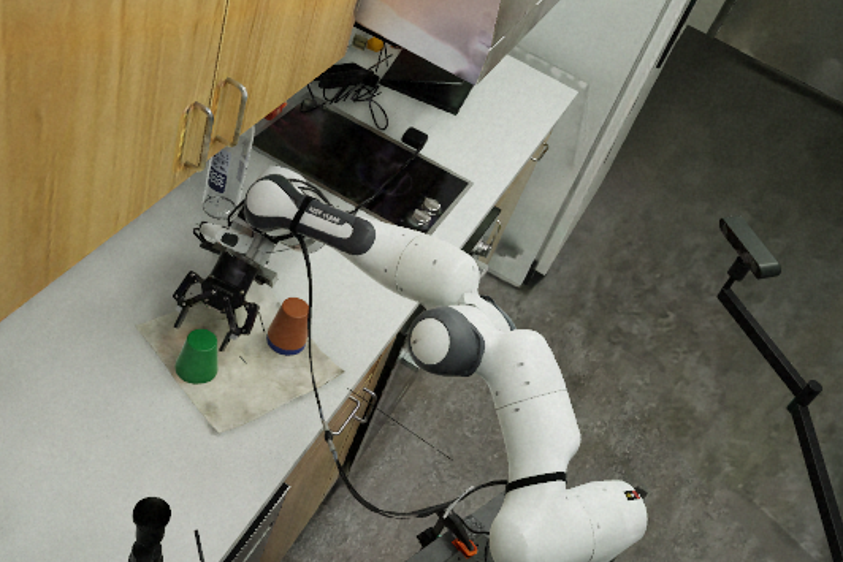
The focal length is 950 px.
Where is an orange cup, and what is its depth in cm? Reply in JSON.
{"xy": [292, 337], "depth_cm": 181.0}
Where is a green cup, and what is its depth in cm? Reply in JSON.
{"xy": [200, 360], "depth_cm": 169.3}
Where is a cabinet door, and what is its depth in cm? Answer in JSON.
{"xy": [59, 54], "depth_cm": 94.0}
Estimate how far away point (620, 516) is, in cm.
137.7
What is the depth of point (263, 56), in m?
1.39
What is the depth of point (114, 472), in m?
1.57
